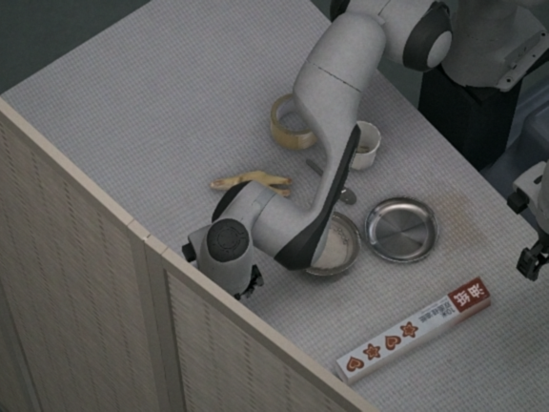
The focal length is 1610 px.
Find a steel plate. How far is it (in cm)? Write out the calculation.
Location: (394, 218)
Endpoints: (364, 228), (439, 228)
Apparent span = 439 - 364 = 75 px
Physical span ≈ 14.0 cm
Distance = focal length × physical span / apparent span = 1610 × 14.0 / 75 = 300.5 cm
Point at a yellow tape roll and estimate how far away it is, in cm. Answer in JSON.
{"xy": [276, 129], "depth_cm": 308.5}
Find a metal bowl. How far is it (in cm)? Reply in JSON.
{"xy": [346, 220], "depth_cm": 299.2}
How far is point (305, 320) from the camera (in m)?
2.938
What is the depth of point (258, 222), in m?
2.620
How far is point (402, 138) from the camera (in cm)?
311.7
